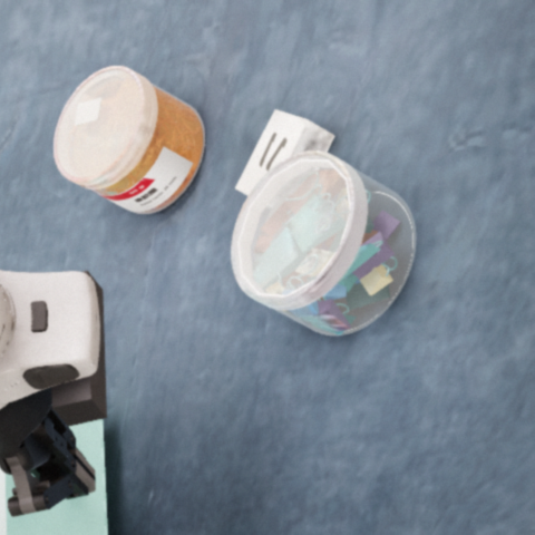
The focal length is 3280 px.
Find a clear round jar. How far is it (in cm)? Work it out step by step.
Position in the image: (380, 273)
Edge pixels: (318, 332), (396, 193)
Size in pixels = √((396 - 318)² + (332 - 193)²) = 159 px
Physical size ≈ 10.1 cm
Depth = focal length × physical size / size in pixels = 3280 × 10.1 / 159 = 208.4 cm
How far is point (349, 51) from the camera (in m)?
2.19
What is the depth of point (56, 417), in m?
2.06
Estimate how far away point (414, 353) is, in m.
2.04
